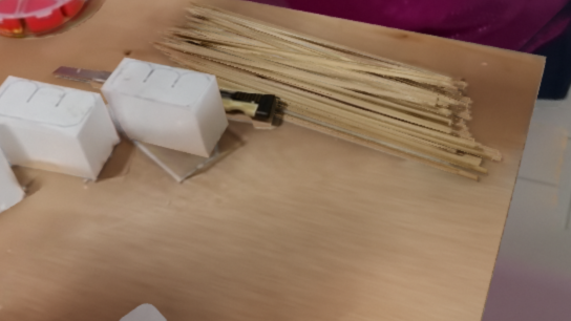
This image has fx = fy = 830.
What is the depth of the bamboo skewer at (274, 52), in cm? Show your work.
Physical span ≈ 25.7 cm
Edges: (157, 32), (452, 84)
Span in the image = √((452 − 157)² + (84 − 32)²) = 300 px
Distance = focal length × physical span ÷ span in the image = 830 × 25.7 ÷ 300 = 71.1 cm
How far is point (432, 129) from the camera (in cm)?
63.6
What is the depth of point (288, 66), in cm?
69.8
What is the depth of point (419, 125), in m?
0.640
